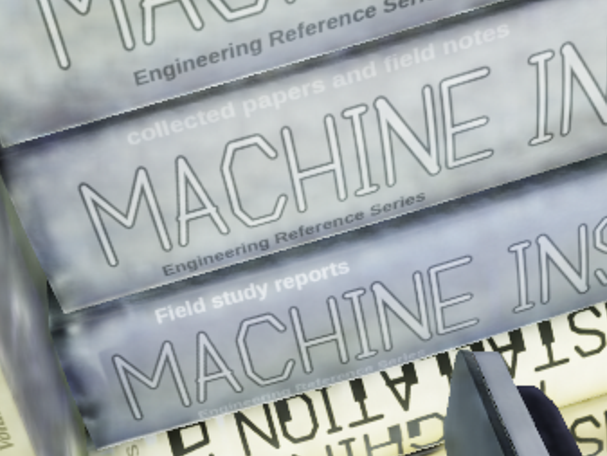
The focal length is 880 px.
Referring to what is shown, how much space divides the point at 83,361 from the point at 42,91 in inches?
2.49

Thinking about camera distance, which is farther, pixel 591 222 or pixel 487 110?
pixel 591 222

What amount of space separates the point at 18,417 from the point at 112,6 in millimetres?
66

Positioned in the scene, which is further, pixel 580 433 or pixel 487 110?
pixel 580 433

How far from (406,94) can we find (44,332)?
0.277 ft

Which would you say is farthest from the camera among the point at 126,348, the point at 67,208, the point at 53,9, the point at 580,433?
the point at 580,433

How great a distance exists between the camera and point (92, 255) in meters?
0.165

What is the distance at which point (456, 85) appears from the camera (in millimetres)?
162

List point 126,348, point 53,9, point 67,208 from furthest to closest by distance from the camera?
1. point 126,348
2. point 67,208
3. point 53,9

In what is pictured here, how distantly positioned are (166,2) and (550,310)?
11.1 centimetres

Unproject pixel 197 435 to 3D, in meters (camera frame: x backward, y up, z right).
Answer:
(-0.201, -0.048, -0.025)

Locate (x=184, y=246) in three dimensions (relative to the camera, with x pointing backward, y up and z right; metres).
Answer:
(-0.169, -0.003, -0.023)

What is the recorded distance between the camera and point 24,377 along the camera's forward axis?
0.144 m

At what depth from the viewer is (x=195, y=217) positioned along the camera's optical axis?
0.542ft

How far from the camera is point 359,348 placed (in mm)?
191

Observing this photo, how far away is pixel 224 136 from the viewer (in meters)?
0.157

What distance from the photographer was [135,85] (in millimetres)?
146

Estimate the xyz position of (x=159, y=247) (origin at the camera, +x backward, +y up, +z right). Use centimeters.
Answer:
(-16.8, -0.4, -2.8)

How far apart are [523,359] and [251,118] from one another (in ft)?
0.306

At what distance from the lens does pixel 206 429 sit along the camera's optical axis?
0.660 feet

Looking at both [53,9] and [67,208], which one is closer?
[53,9]

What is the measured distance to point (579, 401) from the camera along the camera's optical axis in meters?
0.221

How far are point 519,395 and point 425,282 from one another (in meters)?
0.048
